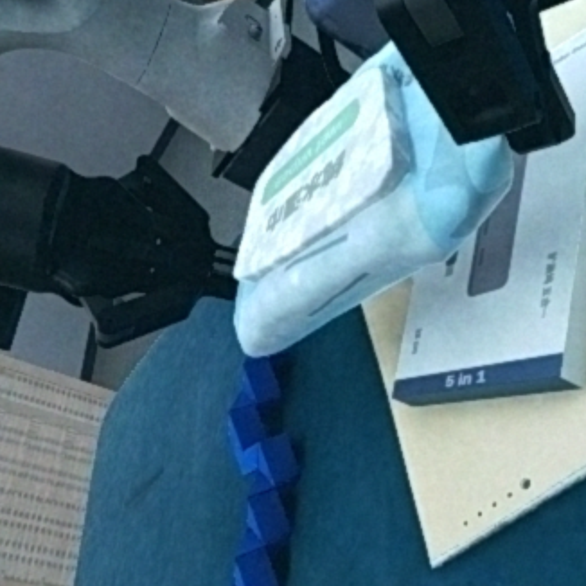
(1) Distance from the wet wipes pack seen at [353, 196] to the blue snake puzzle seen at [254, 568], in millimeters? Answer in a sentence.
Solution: distance from the blue snake puzzle seen at [254, 568] to the wet wipes pack seen at [353, 196] is roughly 268 millimeters
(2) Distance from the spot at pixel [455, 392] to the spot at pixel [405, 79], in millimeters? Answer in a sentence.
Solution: distance from the spot at pixel [405, 79] to the spot at pixel [455, 392] is roughly 148 millimeters
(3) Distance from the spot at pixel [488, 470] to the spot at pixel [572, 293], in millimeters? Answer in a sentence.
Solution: distance from the spot at pixel [572, 293] to the spot at pixel [488, 470] is roughly 91 millimeters
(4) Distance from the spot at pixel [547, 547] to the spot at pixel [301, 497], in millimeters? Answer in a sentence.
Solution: distance from the spot at pixel [301, 497] to the spot at pixel [547, 547] is roughly 208 millimeters
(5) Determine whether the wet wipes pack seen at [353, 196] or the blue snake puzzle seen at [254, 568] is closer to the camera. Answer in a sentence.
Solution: Of the wet wipes pack seen at [353, 196] and the blue snake puzzle seen at [254, 568], the lower depth value goes to the wet wipes pack.
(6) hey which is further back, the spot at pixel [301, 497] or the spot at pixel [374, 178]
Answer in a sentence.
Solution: Of the spot at pixel [301, 497] and the spot at pixel [374, 178], the one sitting further away is the spot at pixel [301, 497].
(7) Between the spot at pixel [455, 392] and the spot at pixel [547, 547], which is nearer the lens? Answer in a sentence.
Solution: The nearer to the camera, of the spot at pixel [547, 547] and the spot at pixel [455, 392], is the spot at pixel [547, 547].
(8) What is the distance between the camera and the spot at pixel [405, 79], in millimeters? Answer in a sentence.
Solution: The spot at pixel [405, 79] sits 303 millimeters from the camera.
